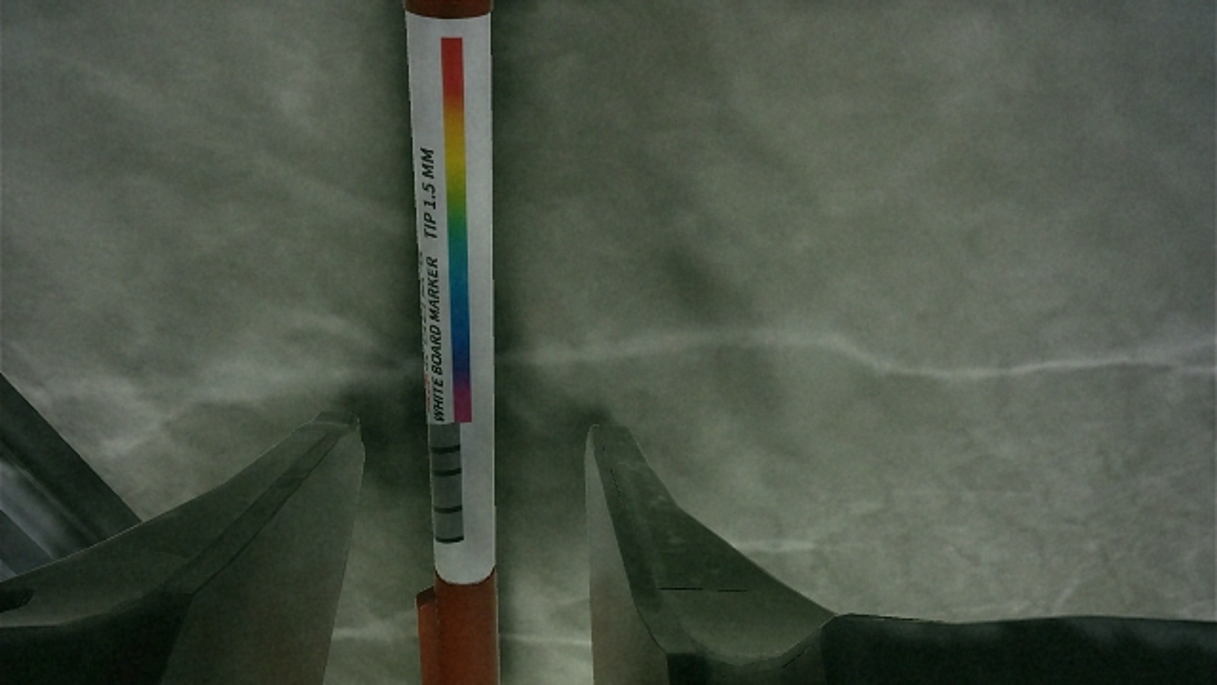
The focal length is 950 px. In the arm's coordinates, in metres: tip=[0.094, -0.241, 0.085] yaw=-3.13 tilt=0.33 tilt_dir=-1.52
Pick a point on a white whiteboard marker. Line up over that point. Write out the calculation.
White whiteboard marker: at (466, 273)
Spot straight below the gripper: (473, 380)
Error right in the picture ~ 0.000 m
Error up in the picture ~ 0.024 m
Picture right, in the arm's axes = (cos(yaw), sin(yaw)) = (cos(-3.13), sin(-3.13)) = (-1.000, -0.012)
Picture up, in the arm's axes = (-sin(yaw), cos(yaw)) = (0.012, -1.000)
Move = error right * picture right + error up * picture up = 0.000 * (-1.000, -0.012) + 0.024 * (0.012, -1.000) = (0.000, -0.024) m
New position = tip + move = (0.094, -0.241) + (0.000, -0.024) = (0.094, -0.265) m
Distance to move = sqrt(0.000**2 + (-0.024)**2) = 0.024 m
Lined up before moving (within 0.02 m)? 0.024 >= 0.02, so no
